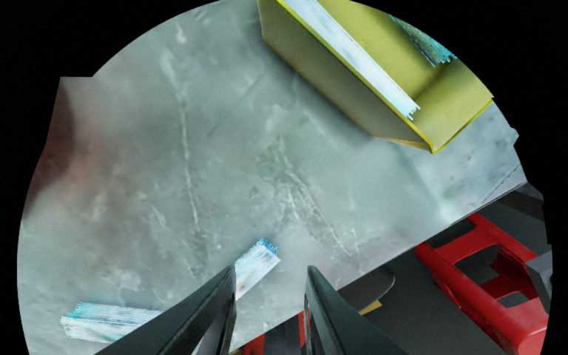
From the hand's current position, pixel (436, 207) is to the right.
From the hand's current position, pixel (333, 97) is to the right.
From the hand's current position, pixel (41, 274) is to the left.
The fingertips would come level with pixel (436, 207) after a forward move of 0.075 m.
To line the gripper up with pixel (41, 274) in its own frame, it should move 0.231 m left and 0.070 m down.
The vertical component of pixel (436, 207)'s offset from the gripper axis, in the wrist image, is 0.003 m up.
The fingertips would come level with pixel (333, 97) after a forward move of 0.060 m.
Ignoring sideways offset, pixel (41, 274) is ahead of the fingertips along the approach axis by 0.080 m.
